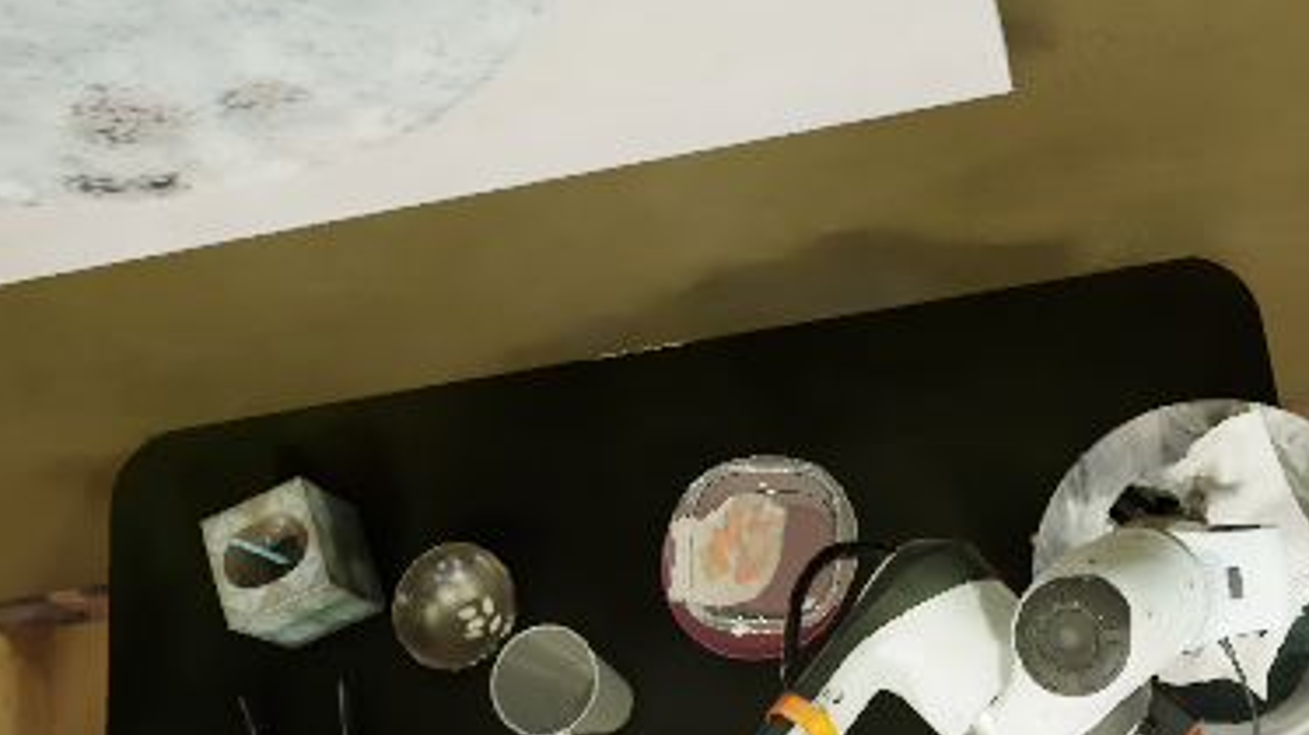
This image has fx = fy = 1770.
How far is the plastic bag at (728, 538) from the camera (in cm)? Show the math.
True span ≈ 10.3 cm
Edge pixels: (725, 604), (730, 497)
Span in pixels = sqrt((730 - 725)^2 + (604 - 497)^2) = 107 px
Distance = focal length * true span / span in pixels = 1770 * 10.3 / 107 = 170.4 cm
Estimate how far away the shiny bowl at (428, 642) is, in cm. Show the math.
True span ≈ 12.3 cm
Edge pixels: (409, 651), (500, 560)
Span in pixels = sqrt((500 - 409)^2 + (651 - 560)^2) = 129 px
Distance = focal length * true span / span in pixels = 1770 * 12.3 / 129 = 168.8 cm
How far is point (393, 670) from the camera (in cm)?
176.2
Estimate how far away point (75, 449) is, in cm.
193.0
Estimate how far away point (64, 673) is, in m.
2.622
